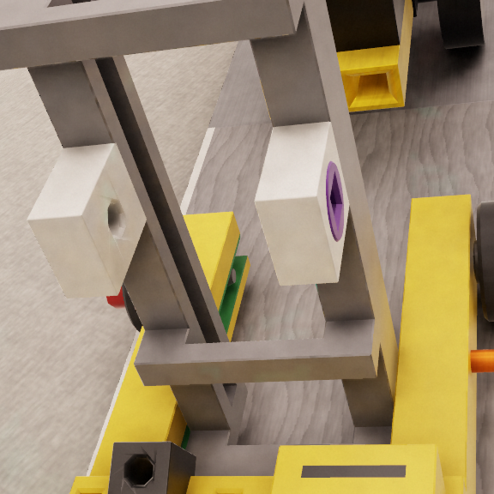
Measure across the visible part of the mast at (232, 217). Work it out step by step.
True span ≈ 5.7 cm
Edge pixels: (45, 256), (365, 190)
Apparent span = √((365 − 45)² + (256 − 190)²) = 327 px
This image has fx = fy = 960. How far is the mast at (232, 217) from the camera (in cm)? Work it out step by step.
Depth = focal length × true span / apparent span = 960 × 5.7 / 327 = 16.7 cm
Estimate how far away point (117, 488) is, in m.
0.180
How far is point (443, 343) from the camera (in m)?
0.208
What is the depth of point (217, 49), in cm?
41.0
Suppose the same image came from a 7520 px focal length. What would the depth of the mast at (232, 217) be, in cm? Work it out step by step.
Depth = focal length × true span / apparent span = 7520 × 5.7 / 327 = 131.1 cm
